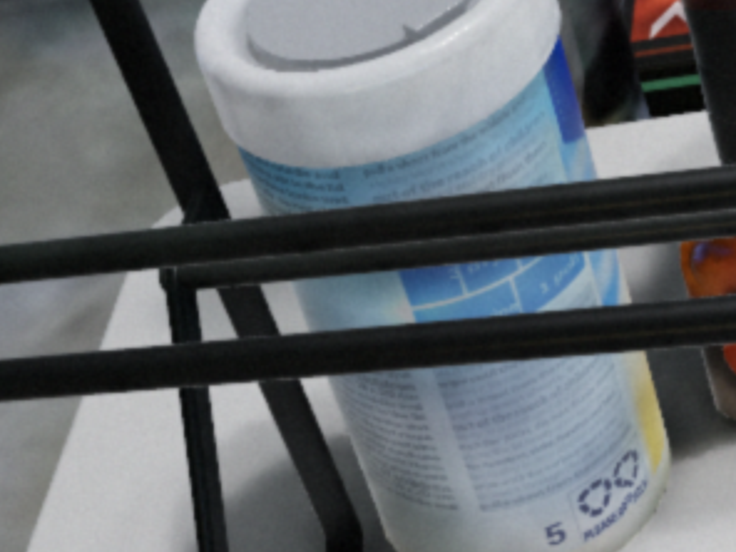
**How far back from the lens is the point at <411, 456>?**
Around 627 mm.

**Is the point at <727, 361> located more distant from the camera compared to the point at <428, 118>?**
yes

**how far apart the point at <411, 456> and the point at <558, 212>**
About 235 mm.

**Looking at this photo, what's the depth of the point at <685, 535>?**
I'd say 654 mm.

**the point at <162, 461> vs the point at <558, 212>, which is further away**
the point at <162, 461>

**Can you measure the point at <590, 478> to the point at <685, 535>?**
Around 45 mm, point to point.

